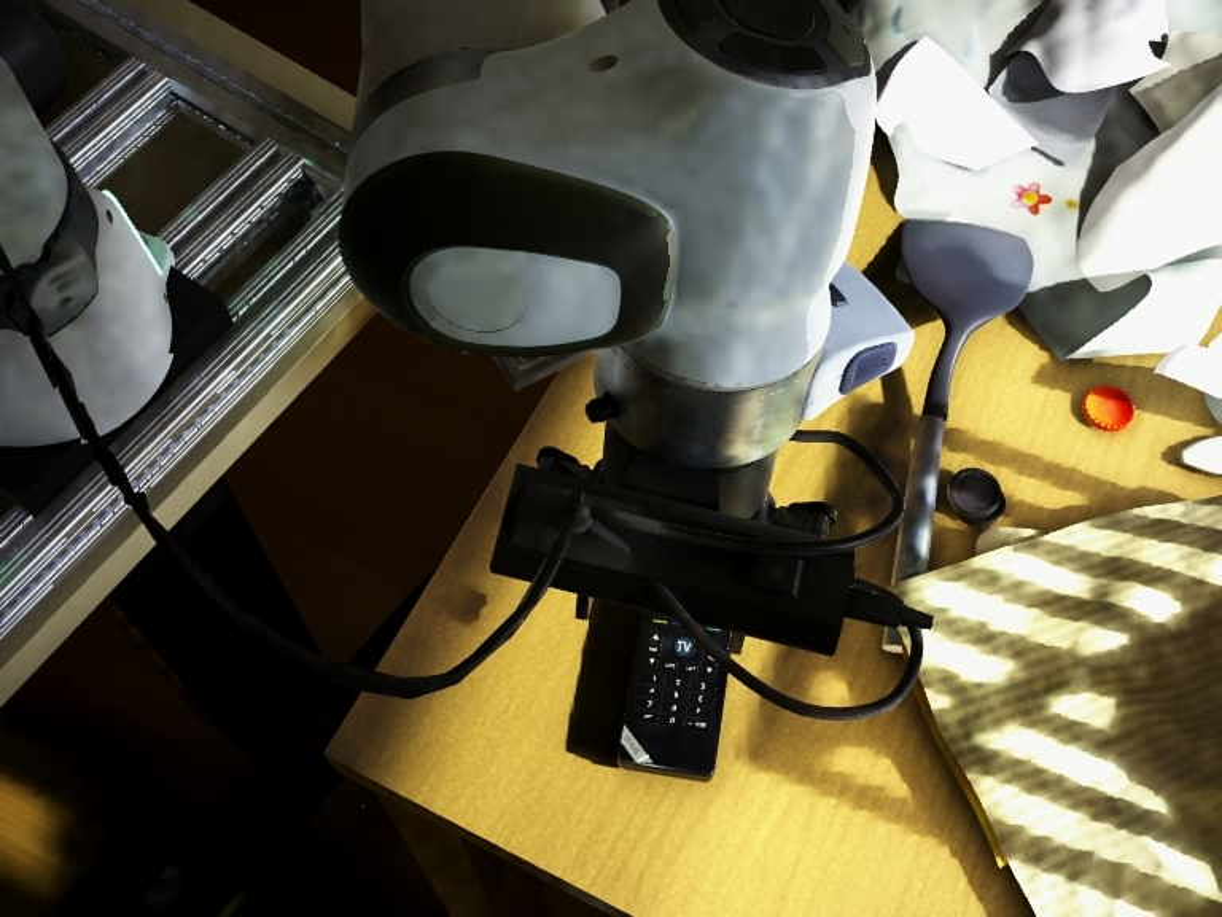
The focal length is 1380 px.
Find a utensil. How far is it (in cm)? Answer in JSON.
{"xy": [965, 255], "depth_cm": 92.8}
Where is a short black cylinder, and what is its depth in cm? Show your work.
Location: (965, 494)
Edges: (947, 492), (1000, 492)
Size in the image = 1000 - 947 = 53 px
Real size: about 3.3 cm
Depth = focal length * real size / size in the image = 1380 * 3.3 / 53 = 85.9 cm
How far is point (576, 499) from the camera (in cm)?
49.8
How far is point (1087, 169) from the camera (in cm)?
97.4
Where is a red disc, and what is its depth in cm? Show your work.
Location: (1117, 413)
Edges: (1083, 400), (1132, 417)
Size in the image = sqrt((1132 - 1083)^2 + (417 - 400)^2) = 52 px
Real size: about 3.2 cm
Depth = focal length * real size / size in the image = 1380 * 3.2 / 52 = 84.9 cm
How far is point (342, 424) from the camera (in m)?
1.758
